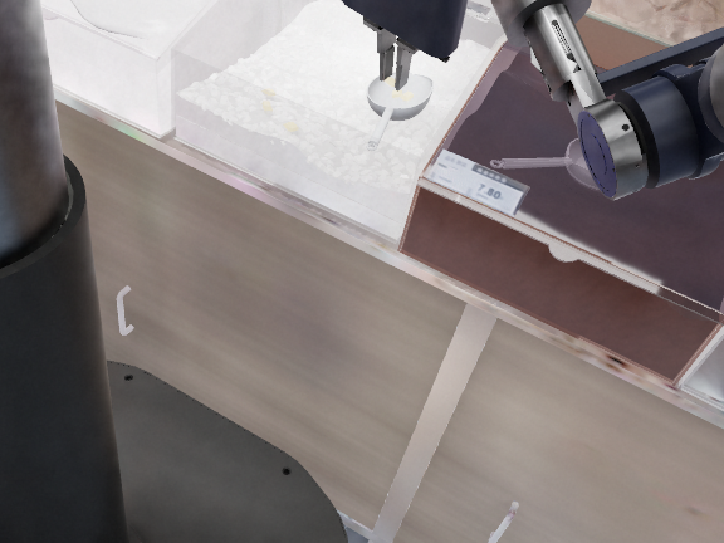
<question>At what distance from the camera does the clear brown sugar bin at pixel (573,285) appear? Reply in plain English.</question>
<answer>From where the picture was taken, the clear brown sugar bin at pixel (573,285) is about 70.7 centimeters away.</answer>
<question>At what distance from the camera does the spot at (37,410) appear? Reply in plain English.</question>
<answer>From where the picture was taken, the spot at (37,410) is about 45.2 centimeters away.</answer>
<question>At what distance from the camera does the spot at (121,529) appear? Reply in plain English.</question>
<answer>From where the picture was taken, the spot at (121,529) is about 68.8 centimeters away.</answer>
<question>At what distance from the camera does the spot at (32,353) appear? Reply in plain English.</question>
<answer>From where the picture was taken, the spot at (32,353) is about 41.7 centimeters away.</answer>
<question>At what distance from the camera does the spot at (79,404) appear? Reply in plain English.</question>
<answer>From where the picture was taken, the spot at (79,404) is about 49.0 centimeters away.</answer>
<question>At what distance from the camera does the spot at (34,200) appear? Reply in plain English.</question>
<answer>From where the picture was taken, the spot at (34,200) is about 37.2 centimeters away.</answer>
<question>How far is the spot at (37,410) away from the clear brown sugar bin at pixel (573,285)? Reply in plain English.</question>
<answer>The vector from the spot at (37,410) to the clear brown sugar bin at pixel (573,285) has a length of 51.4 centimeters.</answer>
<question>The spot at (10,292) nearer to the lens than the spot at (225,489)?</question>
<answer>yep</answer>
